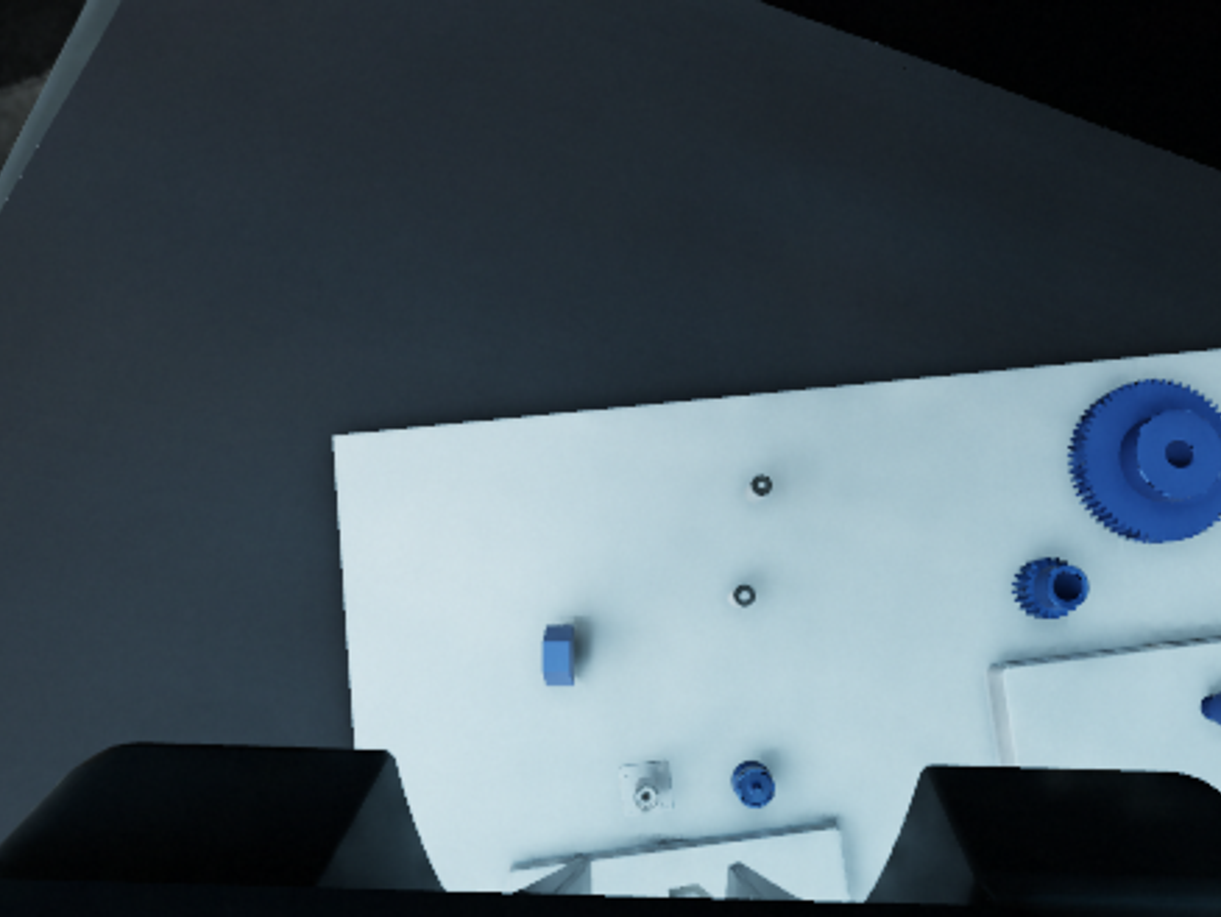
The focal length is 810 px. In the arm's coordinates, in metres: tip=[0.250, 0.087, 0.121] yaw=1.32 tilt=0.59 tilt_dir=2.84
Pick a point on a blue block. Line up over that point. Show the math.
Blue block: at (556, 648)
Spot straight below the gripper: (651, 760)
Gap right in the picture ≈ -0.033 m
Gap up in the picture ≈ 0.040 m
Picture right, in the arm's axes = (cos(yaw), sin(yaw)) = (cos(1.32), sin(1.32)) = (0.248, 0.969)
Picture up, in the arm's axes = (-sin(yaw), cos(yaw)) = (-0.969, 0.248)
Move = gap right × picture right + gap up × picture up = -0.033 × (0.248, 0.969) + 0.040 × (-0.969, 0.248) = (-0.047, -0.022) m
Goal = tip + move = (0.250, 0.087) + (-0.047, -0.022) = (0.203, 0.065) m
Distance to move = √((-0.047)² + (-0.022)²) = 0.052 m
Lined up before the move (within 0.02 m)? 0.052 ≥ 0.02, so no
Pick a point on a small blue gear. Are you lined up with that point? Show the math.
Small blue gear: at (1052, 575)
Spot straight below the gripper: (651, 760)
Gap right in the picture ≈ 0.139 m
Gap up in the picture ≈ 0.070 m
Picture right, in the arm's axes = (cos(yaw), sin(yaw)) = (cos(1.32), sin(1.32)) = (0.248, 0.969)
Picture up, in the arm's axes = (-sin(yaw), cos(yaw)) = (-0.969, 0.248)
Move = gap right × picture right + gap up × picture up = 0.139 × (0.248, 0.969) + 0.070 × (-0.969, 0.248) = (-0.033, 0.152) m
Goal = tip + move = (0.250, 0.087) + (-0.033, 0.152) = (0.217, 0.239) m
Distance to move = √((-0.033)² + 0.152²) = 0.156 m
Lined up (within 0.02 m)? 0.156 ≥ 0.02, so no
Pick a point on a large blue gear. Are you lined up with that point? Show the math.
Large blue gear: at (1135, 480)
Spot straight below the gripper: (651, 760)
Gap right in the picture ≈ 0.174 m
Gap up in the picture ≈ 0.106 m
Picture right, in the arm's axes = (cos(yaw), sin(yaw)) = (cos(1.32), sin(1.32)) = (0.248, 0.969)
Picture up, in the arm's axes = (-sin(yaw), cos(yaw)) = (-0.969, 0.248)
Move = gap right × picture right + gap up × picture up = 0.174 × (0.248, 0.969) + 0.106 × (-0.969, 0.248) = (-0.060, 0.195) m
Goal = tip + move = (0.250, 0.087) + (-0.060, 0.195) = (0.190, 0.282) m
Distance to move = √((-0.060)² + 0.195²) = 0.204 m
Lined up (within 0.02 m)? 0.204 ≥ 0.02, so no
